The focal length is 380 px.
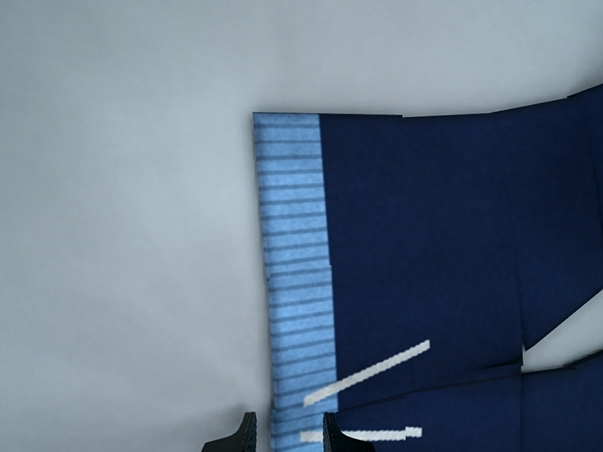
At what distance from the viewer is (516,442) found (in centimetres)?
23.1

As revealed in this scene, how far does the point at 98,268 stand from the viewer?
0.500ft

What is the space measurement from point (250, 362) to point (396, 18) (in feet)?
0.63

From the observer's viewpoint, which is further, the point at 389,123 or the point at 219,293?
the point at 389,123

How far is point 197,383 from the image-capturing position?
0.550 feet

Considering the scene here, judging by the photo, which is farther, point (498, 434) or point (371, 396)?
point (498, 434)

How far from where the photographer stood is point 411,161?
20.3 cm

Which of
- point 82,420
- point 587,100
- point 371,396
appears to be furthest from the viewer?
point 587,100

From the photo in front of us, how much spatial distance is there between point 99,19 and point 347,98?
0.374 feet

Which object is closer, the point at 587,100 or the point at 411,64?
the point at 411,64

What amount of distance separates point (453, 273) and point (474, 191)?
0.05m

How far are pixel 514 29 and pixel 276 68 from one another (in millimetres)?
161

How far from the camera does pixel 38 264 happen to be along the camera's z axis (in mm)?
145

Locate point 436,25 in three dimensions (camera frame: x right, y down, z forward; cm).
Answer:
(7.5, -11.2, 21.5)

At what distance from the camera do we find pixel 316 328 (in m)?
0.18

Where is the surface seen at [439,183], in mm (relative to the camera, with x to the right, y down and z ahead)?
(76, -23, 211)

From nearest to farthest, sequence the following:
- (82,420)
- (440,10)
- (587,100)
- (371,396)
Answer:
(82,420) → (371,396) → (440,10) → (587,100)

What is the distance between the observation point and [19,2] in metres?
0.14

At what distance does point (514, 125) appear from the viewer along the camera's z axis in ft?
0.76

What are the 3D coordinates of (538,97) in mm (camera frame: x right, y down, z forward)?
(151, -82, 246)

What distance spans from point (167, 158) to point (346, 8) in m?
0.12

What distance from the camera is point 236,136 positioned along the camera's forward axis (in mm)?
173

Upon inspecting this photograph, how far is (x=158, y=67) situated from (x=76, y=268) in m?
0.09
